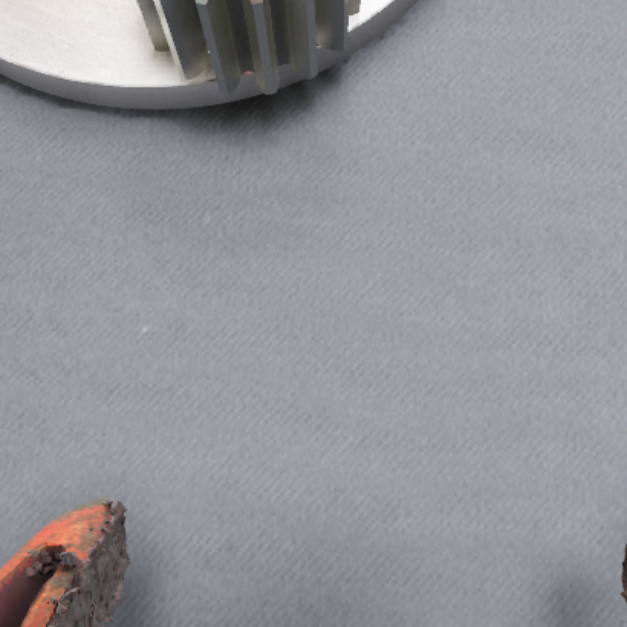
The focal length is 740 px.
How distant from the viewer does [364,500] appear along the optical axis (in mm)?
129

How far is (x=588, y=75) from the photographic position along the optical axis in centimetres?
15.2

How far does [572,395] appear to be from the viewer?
5.24 inches

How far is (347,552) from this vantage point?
4.96 inches

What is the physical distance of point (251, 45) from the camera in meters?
0.133

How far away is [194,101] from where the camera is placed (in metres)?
0.150

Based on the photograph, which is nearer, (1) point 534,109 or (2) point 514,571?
(2) point 514,571

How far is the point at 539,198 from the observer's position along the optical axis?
14.4 cm

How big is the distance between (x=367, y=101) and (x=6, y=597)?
11.2cm

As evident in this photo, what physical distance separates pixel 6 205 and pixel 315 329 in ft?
0.215

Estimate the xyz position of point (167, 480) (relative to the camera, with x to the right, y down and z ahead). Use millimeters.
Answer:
(-26, 30, 131)

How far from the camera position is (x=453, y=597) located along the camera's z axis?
0.405ft

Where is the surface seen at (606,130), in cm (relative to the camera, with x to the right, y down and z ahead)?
(5.7, -3.5, 14.8)

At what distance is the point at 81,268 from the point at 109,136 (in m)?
0.028

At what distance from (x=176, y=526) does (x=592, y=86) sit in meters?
0.117

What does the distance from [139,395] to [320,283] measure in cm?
3.9

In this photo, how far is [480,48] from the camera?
15.4 centimetres

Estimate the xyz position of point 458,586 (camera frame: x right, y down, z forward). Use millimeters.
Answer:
(25, 47, 124)

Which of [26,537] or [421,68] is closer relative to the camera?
[26,537]

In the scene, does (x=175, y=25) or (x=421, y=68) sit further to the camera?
(x=421, y=68)

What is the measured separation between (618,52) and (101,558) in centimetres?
13.6
